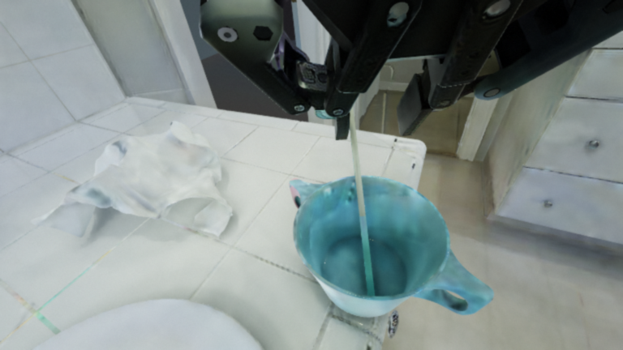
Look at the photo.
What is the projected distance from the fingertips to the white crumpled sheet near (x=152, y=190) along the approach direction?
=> around 8.5cm
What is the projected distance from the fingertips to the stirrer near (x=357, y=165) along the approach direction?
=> around 3.6cm
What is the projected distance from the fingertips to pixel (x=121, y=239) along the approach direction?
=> around 9.3cm
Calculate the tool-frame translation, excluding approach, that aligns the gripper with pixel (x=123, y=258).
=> left 22.2cm and down 9.1cm
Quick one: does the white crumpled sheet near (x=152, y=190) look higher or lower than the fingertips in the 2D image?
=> lower
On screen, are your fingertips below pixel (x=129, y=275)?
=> no
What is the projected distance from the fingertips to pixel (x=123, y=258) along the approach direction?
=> around 7.9cm
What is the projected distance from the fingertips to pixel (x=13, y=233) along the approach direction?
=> around 10.1cm
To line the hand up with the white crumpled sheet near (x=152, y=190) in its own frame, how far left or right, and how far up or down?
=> left 21.0cm and down 2.5cm
